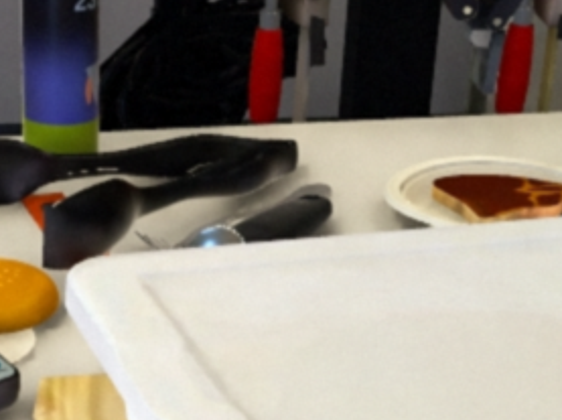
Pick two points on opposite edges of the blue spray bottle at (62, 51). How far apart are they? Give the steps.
True span ≈ 4.9 cm
Endpoints: (22, 51), (99, 51)
Span in the image = 99 − 22 = 77 px
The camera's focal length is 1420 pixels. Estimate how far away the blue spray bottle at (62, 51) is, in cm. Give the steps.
Distance from the camera = focal length × true span ÷ span in the image = 1420 × 4.9 ÷ 77 = 90.4 cm
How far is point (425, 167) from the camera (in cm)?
92.8
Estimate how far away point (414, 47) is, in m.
1.174
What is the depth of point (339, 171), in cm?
96.7
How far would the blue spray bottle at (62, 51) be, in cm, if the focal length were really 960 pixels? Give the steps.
Distance from the camera = focal length × true span ÷ span in the image = 960 × 4.9 ÷ 77 = 61.1 cm
